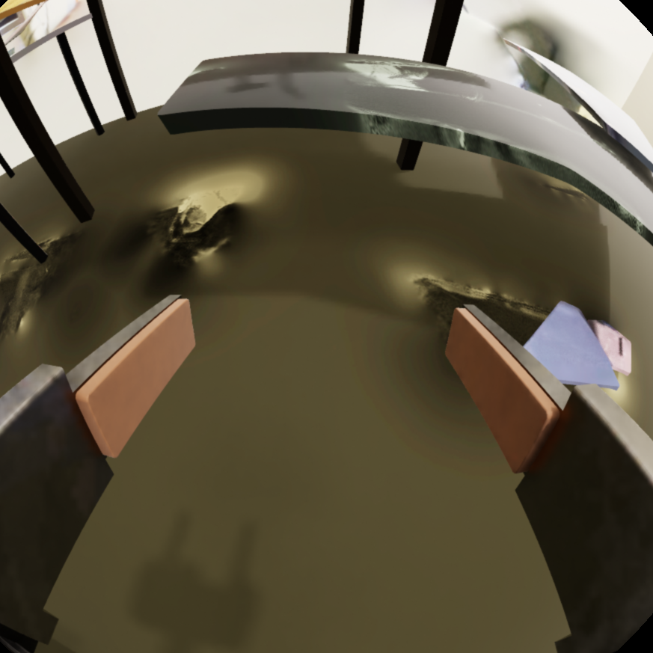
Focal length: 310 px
Work out how far pixel (357, 55) is from the camera's viewpoint. Give it in m. Digits only. 0.357
Say how far the pale pink block at (601, 329) is from pixel (596, 184). Give it in m. Digits only. 0.355
Depth-wise, the dark bench at (606, 167) or the pale pink block at (601, 329): which comes first? dark bench
What's the range from the camera to pixel (405, 77)? Give it in m. Digits only. 0.324
Distance from pixel (580, 322) to the dark bench at (606, 167)? Give it in m. Digits only. 0.284
Could you figure out which of pixel (547, 115) and pixel (580, 322) is farther away? pixel (580, 322)
Determine the distance from pixel (97, 411) to pixel (357, 55). Give it in m. Digits only. 0.556
Compared to pixel (97, 411), how much farther from the lens is pixel (480, 135)? Give it in m. Digits only. 0.218
